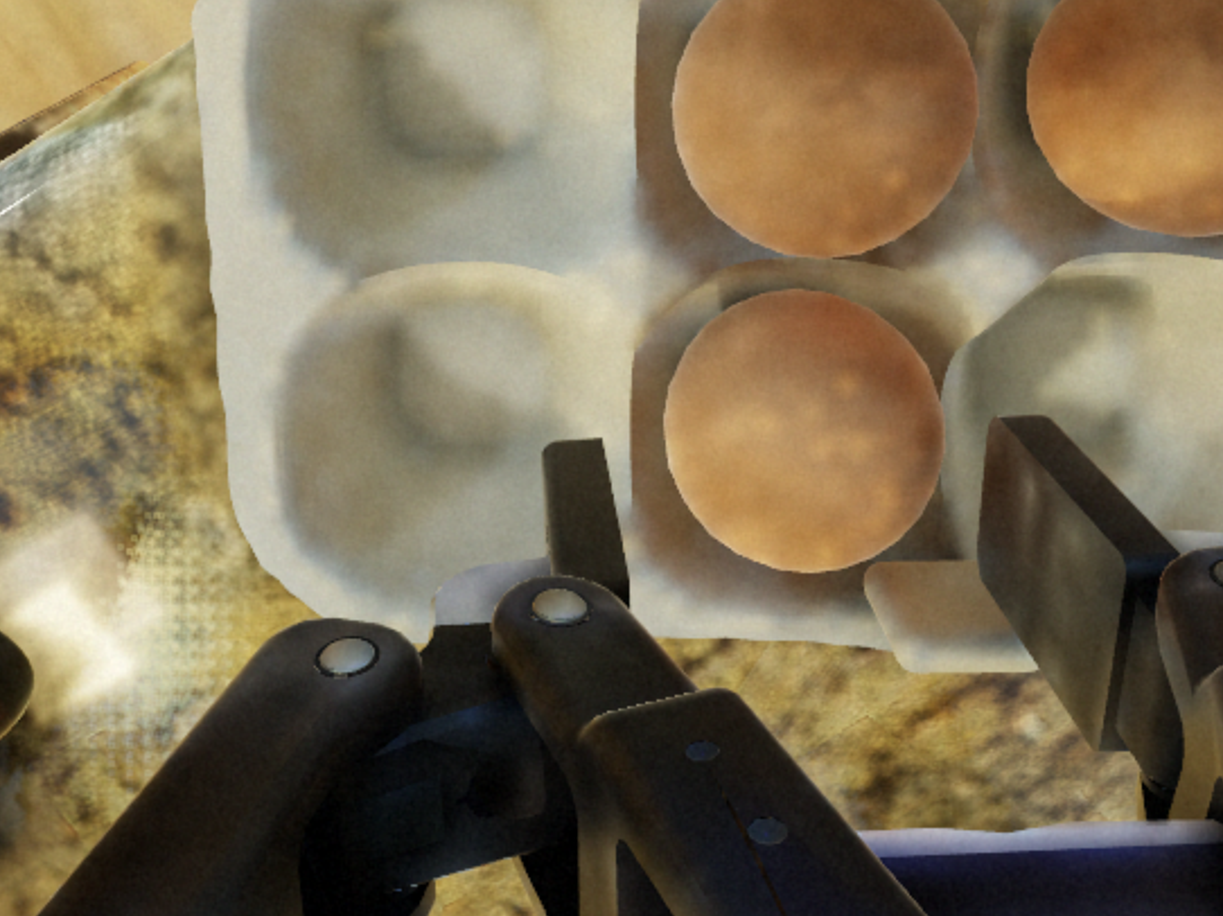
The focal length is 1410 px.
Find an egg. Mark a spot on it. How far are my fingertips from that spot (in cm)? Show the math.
Where the fingertips would meet: pixel (791, 489), depth ~ 16.9 cm
Egg: pixel (831, 427), depth ~ 16.9 cm
Ahead = object depth - fingertip depth = 16.9 - 16.9 = 0.0 cm
Right of the fingertips ~ 0.5 cm
Down from the fingertips ~ -0.7 cm
Straight-line distance = sqrt(ahead**2 + right**2 + down**2) = sqrt(0.0**2 + 0.5**2 + (-0.7)**2) = 0.9 cm
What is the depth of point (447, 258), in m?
0.193
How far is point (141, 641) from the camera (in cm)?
23.8
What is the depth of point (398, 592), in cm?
20.0
